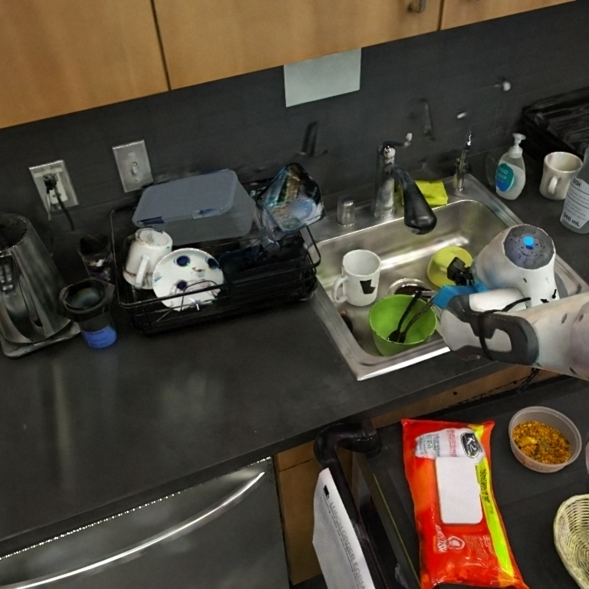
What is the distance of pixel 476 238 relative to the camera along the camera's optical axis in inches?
62.36

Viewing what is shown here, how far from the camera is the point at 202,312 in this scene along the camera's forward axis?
123.9 centimetres

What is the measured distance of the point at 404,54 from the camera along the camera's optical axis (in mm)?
1383

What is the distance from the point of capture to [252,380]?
1.171 m

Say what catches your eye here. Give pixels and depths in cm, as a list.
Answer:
- white mug (366, 286): 141.8 cm
- beige woven basket (566, 553): 93.0 cm
- black blue container (86, 301): 123.0 cm
- translucent plastic container (216, 203): 120.8 cm

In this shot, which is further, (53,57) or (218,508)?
(218,508)

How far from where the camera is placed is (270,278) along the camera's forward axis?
121.3cm

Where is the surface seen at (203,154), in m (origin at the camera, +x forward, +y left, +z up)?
(1.361, 0.198, 0.305)

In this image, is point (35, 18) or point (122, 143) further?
point (122, 143)

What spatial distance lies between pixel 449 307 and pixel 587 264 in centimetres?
59.4

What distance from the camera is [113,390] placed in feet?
3.836

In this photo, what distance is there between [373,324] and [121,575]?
0.708 meters

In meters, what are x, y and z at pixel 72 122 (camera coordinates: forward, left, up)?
(1.206, 0.429, 0.333)

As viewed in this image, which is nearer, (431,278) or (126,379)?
(126,379)

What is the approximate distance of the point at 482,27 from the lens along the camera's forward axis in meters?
1.415

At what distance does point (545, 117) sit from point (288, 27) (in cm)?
92.4

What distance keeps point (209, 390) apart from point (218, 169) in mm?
519

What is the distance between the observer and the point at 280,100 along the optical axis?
1.343 meters
